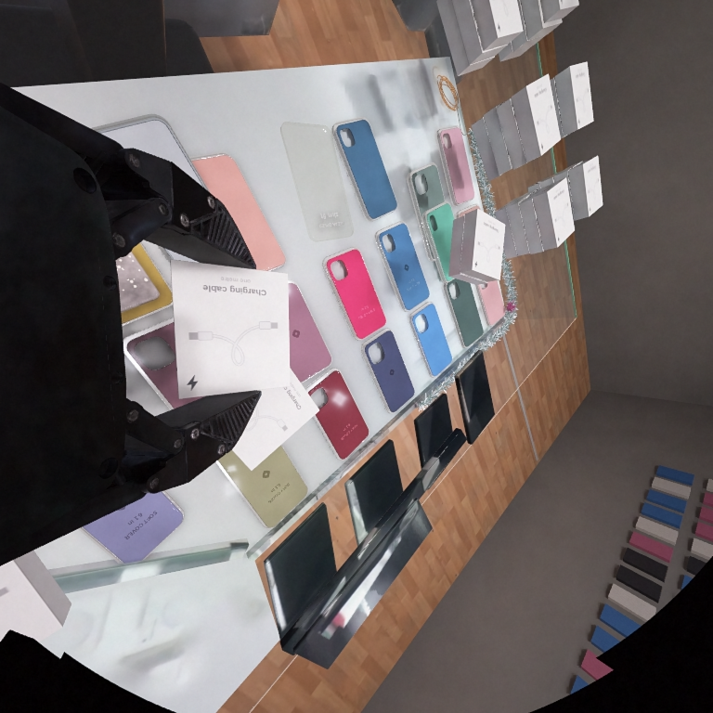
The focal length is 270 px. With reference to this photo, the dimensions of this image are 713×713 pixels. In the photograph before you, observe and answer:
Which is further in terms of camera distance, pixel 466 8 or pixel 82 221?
pixel 466 8

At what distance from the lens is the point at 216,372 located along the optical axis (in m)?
0.169

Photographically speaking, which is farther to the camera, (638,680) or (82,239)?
(82,239)

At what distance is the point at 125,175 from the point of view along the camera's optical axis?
9.2cm

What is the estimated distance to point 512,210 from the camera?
1.376 feet

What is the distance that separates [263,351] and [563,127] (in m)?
0.573

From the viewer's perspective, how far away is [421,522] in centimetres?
32.7

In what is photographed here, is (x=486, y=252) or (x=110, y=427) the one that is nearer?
(x=110, y=427)

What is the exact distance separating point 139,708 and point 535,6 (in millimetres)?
653

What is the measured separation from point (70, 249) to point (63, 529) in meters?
0.076

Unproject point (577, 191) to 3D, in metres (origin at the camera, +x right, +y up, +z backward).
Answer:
(0.361, 0.269, -0.444)

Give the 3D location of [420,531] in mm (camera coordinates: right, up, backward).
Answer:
(76, -210, -327)

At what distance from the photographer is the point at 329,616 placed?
10.36 inches

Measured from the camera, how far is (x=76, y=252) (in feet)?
0.198

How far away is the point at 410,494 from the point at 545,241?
41.3 centimetres

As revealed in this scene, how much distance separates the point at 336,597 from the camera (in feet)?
0.883

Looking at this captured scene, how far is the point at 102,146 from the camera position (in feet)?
0.278

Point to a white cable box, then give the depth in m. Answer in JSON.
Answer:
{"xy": [220, 305], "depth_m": 0.167}
